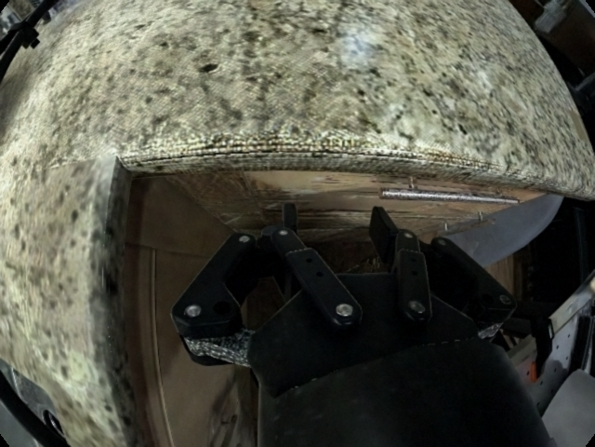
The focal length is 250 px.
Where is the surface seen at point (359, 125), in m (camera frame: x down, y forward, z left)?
(-0.061, 0.145, -0.039)

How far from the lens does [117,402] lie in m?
0.108

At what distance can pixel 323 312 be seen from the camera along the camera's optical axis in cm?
7.5

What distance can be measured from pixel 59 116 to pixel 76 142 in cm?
5.6

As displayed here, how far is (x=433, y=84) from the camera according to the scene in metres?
0.156

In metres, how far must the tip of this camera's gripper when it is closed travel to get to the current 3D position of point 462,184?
0.209

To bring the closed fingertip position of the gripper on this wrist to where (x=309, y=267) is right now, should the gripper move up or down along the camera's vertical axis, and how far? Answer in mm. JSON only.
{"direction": "down", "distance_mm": 21}

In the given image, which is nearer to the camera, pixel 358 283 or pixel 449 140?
pixel 358 283

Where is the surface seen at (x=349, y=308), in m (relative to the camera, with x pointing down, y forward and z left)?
(0.026, 0.073, -0.016)

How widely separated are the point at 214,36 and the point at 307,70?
88mm

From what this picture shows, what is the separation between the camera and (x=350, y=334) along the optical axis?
0.072m

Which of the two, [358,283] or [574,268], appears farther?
[574,268]

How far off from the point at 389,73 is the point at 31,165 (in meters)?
0.323

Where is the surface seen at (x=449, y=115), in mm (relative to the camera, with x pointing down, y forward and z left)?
(-81, 152, -113)

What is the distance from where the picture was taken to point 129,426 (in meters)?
0.106

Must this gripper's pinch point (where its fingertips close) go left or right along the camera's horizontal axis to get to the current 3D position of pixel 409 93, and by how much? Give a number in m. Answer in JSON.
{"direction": "right", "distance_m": 0.057}

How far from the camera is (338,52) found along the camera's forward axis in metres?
0.157

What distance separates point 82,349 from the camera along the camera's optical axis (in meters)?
0.112

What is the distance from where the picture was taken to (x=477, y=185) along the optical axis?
10.36 inches

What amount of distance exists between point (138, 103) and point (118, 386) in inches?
7.84

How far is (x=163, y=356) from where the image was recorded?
0.727 feet

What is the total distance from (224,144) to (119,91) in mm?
116

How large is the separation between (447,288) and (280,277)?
0.093m

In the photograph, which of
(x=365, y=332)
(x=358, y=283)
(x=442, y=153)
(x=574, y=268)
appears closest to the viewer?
(x=365, y=332)

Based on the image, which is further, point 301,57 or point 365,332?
point 301,57

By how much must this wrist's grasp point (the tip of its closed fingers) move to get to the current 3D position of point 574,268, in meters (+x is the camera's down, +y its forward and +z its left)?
(0.187, 0.380, -1.092)

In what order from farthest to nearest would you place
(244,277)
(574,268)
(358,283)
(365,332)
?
1. (574,268)
2. (244,277)
3. (358,283)
4. (365,332)
